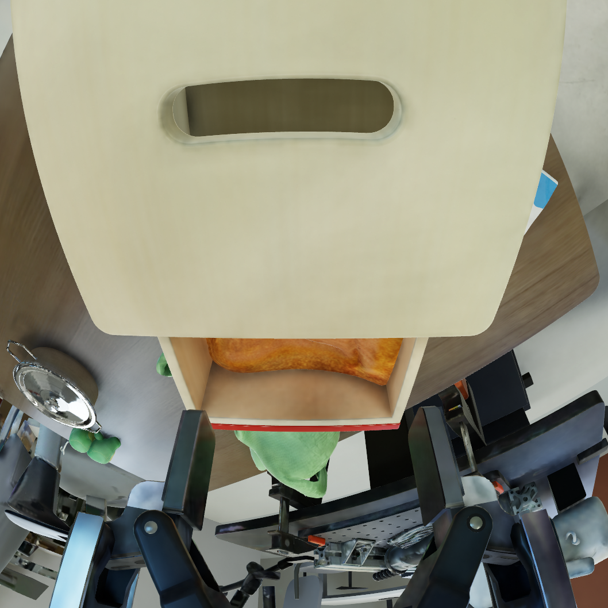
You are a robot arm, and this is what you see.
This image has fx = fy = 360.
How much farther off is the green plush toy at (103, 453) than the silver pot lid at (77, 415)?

Around 6.5 cm

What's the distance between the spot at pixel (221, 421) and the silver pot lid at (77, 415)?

Around 23.6 cm

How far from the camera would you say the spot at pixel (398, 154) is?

Around 8.1 cm

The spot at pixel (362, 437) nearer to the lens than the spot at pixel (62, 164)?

No

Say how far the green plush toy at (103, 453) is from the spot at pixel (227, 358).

Around 32.1 cm

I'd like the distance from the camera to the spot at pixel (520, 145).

Around 7.7 cm

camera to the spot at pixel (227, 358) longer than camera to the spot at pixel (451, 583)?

Yes

